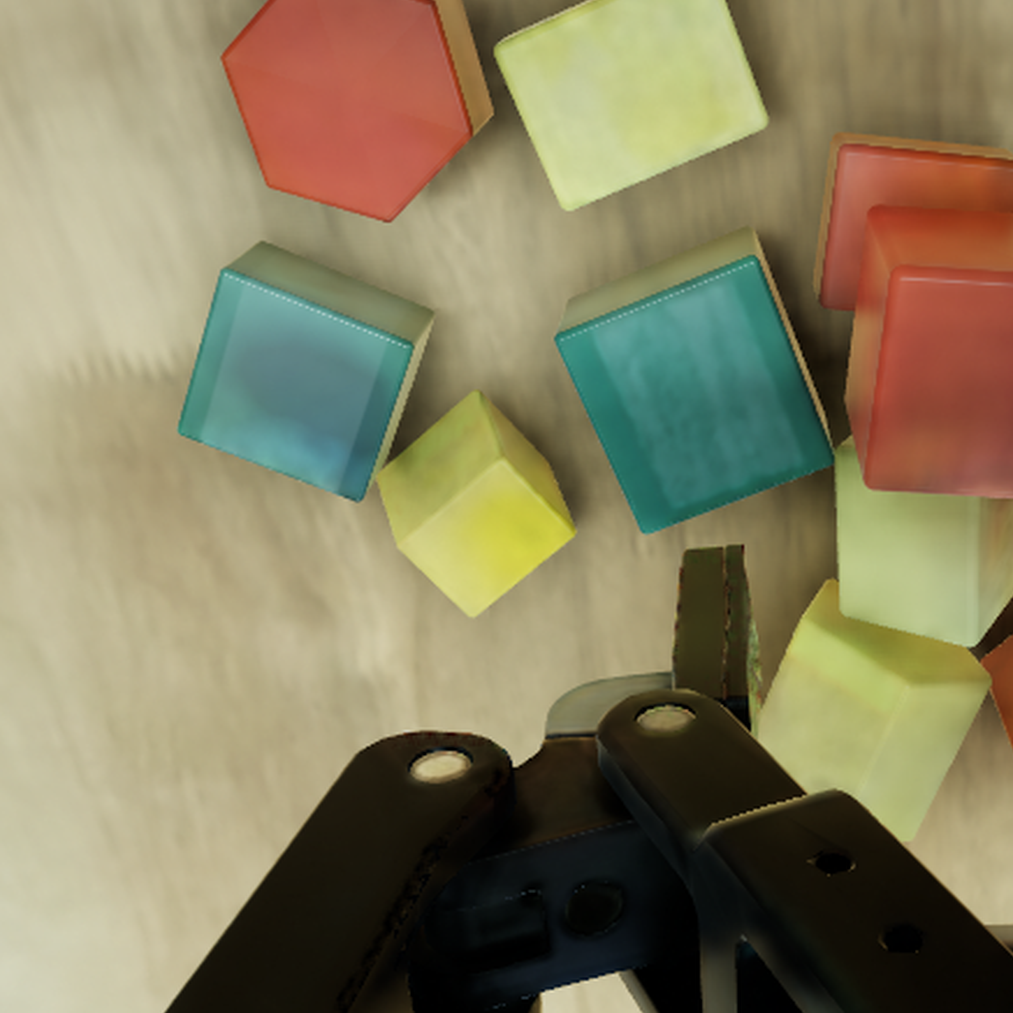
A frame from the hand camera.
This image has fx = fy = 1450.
need width of the teal block seen at 341,383
Tell me briefly.

roughly 0.035m

